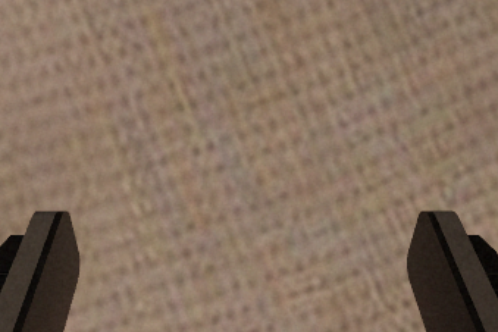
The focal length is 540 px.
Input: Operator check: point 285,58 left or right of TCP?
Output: right
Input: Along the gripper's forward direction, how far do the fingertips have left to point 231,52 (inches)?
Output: around 5.7 in
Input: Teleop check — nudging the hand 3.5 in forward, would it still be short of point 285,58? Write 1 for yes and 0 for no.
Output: 1
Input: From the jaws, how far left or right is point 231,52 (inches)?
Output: 0.1 in left
